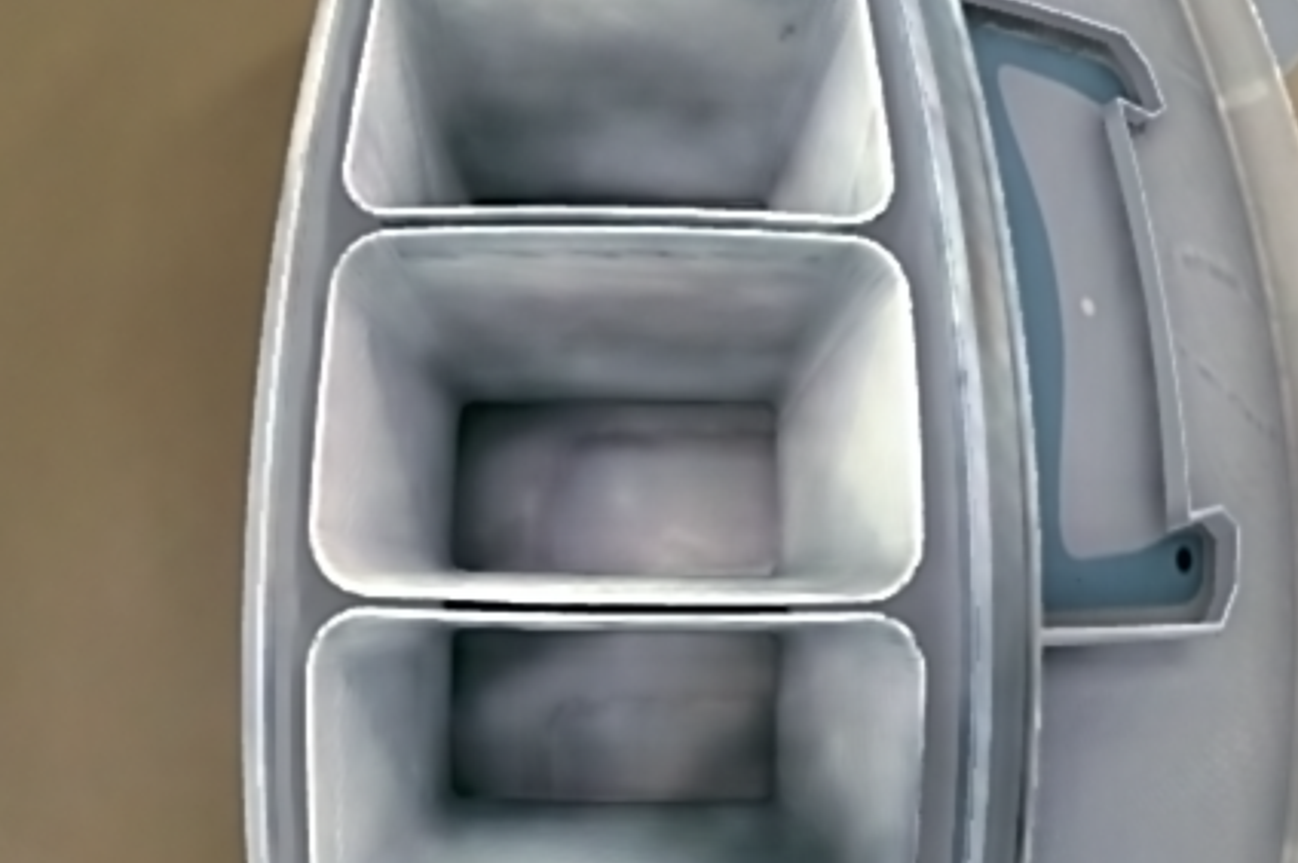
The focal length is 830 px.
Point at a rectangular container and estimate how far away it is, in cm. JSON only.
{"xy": [724, 414], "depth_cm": 21.2}
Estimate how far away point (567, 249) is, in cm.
12.8
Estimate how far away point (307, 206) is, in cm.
12.1
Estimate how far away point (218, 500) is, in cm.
21.6
